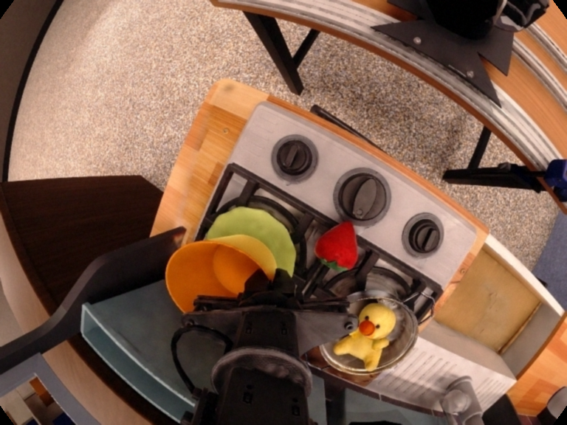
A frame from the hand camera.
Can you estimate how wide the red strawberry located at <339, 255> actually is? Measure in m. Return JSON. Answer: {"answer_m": 0.037}
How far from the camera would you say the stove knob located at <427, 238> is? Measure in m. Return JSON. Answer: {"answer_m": 0.196}
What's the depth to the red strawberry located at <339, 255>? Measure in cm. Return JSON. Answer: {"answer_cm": 19.0}
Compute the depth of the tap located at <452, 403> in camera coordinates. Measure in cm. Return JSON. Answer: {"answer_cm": 18.8}
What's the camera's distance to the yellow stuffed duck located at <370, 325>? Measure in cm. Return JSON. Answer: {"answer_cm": 18.6}
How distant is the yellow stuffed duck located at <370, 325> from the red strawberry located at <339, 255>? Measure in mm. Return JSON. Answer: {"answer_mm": 73}
